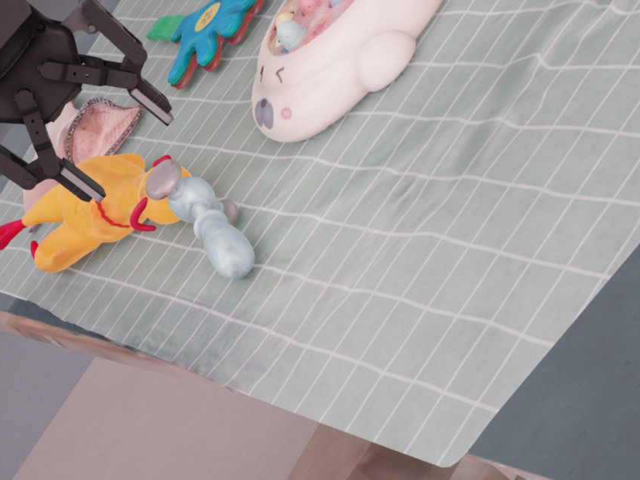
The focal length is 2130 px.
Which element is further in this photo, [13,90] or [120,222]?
[120,222]

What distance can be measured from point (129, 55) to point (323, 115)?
0.593ft

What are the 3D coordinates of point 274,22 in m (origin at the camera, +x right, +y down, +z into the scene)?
(-0.037, -0.175, 1.715)

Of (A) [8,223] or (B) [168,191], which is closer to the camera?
(B) [168,191]

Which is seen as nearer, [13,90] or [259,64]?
[13,90]

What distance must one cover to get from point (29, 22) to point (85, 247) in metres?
0.402

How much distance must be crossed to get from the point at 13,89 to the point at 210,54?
43.2cm

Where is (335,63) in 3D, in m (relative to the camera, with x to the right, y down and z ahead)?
(0.011, -0.132, 1.595)

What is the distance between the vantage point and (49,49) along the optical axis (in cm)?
147.8

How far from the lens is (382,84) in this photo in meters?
1.576

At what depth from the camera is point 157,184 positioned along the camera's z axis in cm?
160.6

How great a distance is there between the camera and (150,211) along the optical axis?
1695 millimetres

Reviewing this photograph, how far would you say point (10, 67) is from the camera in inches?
57.24

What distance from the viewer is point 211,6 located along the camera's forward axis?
1.980 metres

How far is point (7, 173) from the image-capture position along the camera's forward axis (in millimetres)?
1501

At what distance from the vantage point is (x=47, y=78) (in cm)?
147.6

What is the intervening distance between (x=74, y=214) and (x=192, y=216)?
0.730 feet
